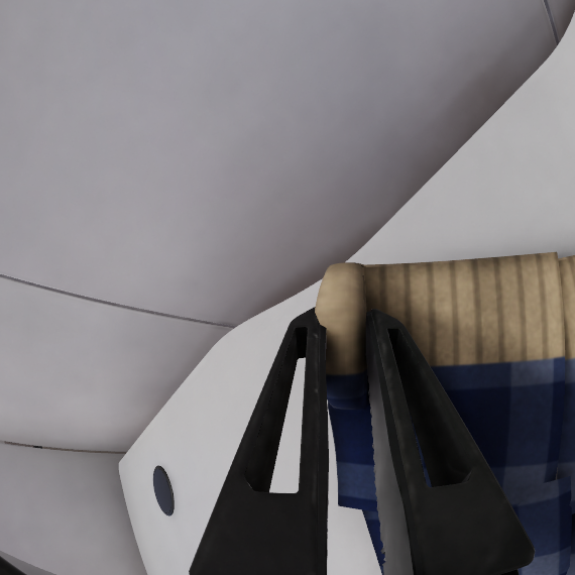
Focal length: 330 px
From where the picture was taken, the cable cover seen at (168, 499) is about 279 mm away.
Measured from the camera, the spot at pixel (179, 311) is 286 mm away.
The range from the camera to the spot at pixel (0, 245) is 168 mm.
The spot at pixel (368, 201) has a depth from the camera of 244 mm.
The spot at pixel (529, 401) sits 72 mm from the camera.
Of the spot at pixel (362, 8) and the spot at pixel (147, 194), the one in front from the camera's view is the spot at pixel (362, 8).
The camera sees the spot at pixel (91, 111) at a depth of 132 mm.
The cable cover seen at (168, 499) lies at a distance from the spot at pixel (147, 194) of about 296 mm.
